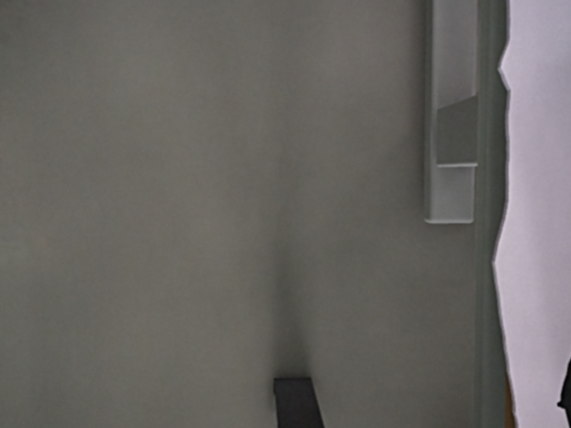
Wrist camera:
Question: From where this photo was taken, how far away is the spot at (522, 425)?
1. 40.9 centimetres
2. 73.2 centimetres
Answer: 1

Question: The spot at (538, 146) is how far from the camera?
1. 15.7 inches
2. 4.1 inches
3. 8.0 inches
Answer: 1

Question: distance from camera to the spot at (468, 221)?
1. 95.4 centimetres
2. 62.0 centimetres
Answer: 1

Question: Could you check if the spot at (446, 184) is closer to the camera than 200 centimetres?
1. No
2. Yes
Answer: 2

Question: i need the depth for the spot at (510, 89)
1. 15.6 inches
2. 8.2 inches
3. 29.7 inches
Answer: 1

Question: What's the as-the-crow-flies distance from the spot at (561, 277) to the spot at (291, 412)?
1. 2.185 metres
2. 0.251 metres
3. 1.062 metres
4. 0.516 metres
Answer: 4

